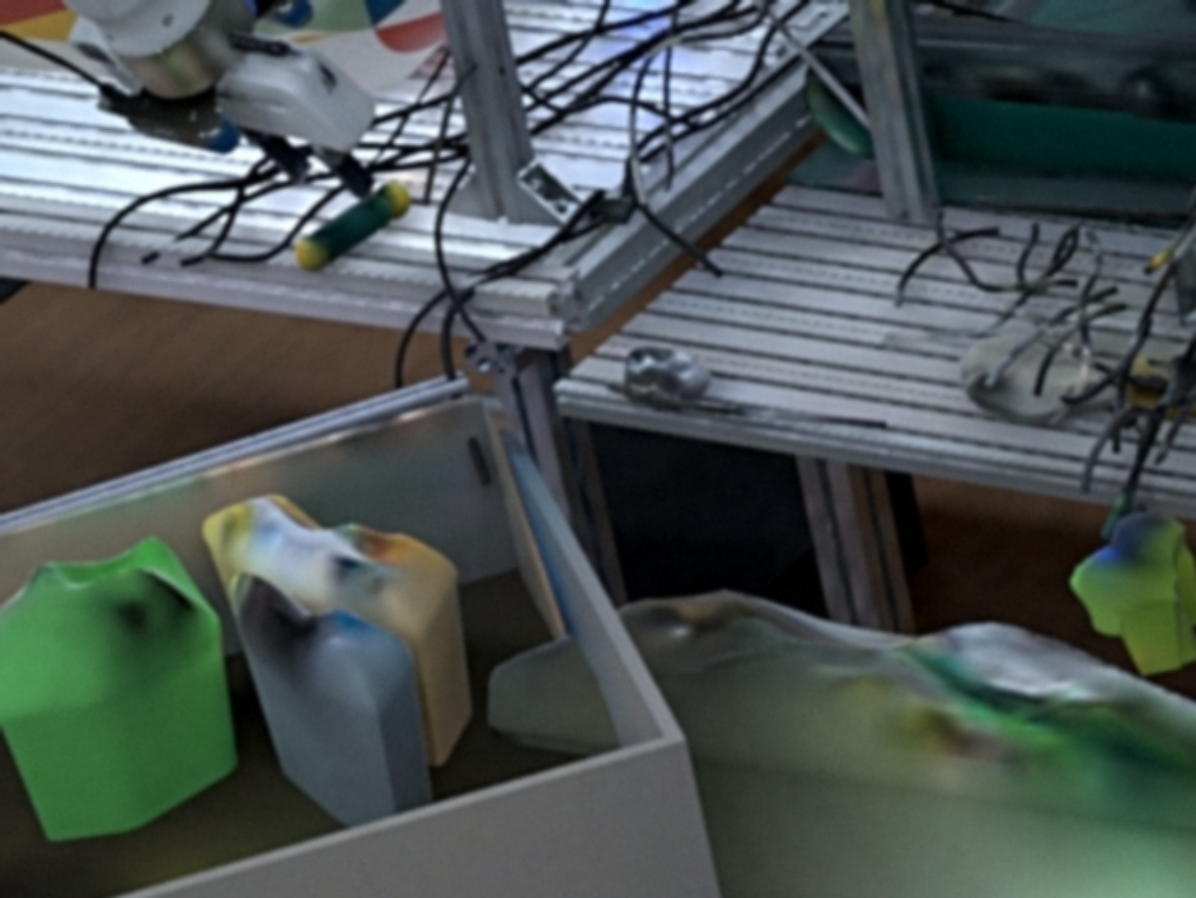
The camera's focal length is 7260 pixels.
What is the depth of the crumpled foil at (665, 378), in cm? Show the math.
True size ≈ 5.5 cm
Edge pixels: (624, 374), (709, 384)
Size in pixels = √((709 − 624)² + (384 − 374)²) = 86 px
Depth = focal length × true size ÷ size in pixels = 7260 × 5.5 ÷ 86 = 464.3 cm
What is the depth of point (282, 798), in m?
4.517
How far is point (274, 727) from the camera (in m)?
4.517
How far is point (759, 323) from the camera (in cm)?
465.5
